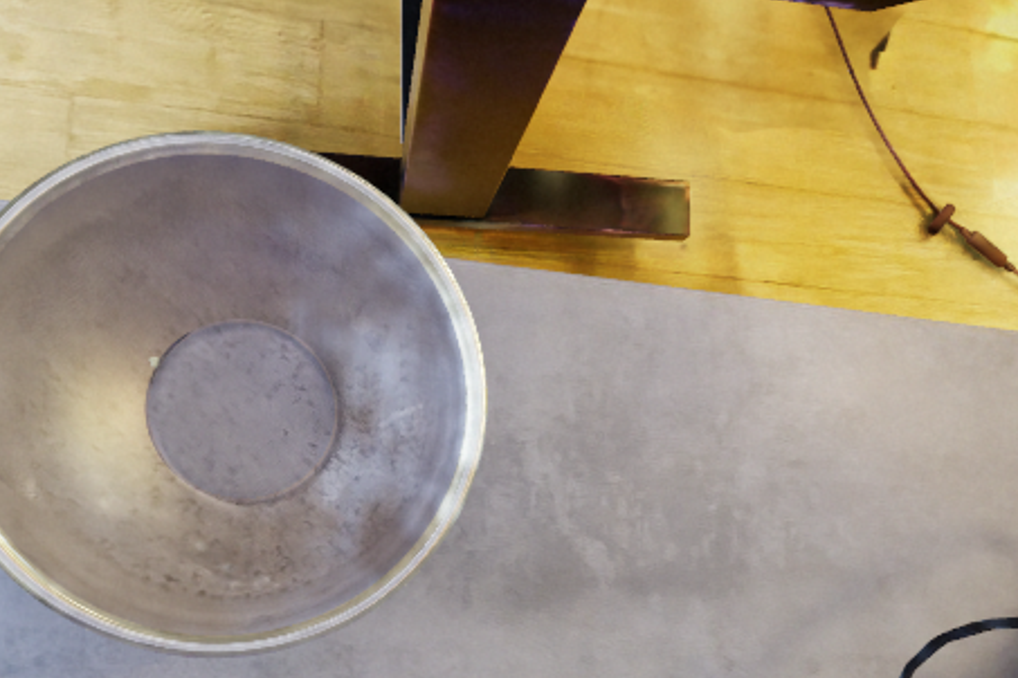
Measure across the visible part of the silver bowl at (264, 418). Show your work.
Actual size ~ 20.0 cm
Opposite edges: (206, 130), (206, 657)
Size in the image = 657 - 130 = 527 px
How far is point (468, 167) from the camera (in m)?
0.952
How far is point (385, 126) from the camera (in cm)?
122.8
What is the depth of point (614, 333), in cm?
51.3
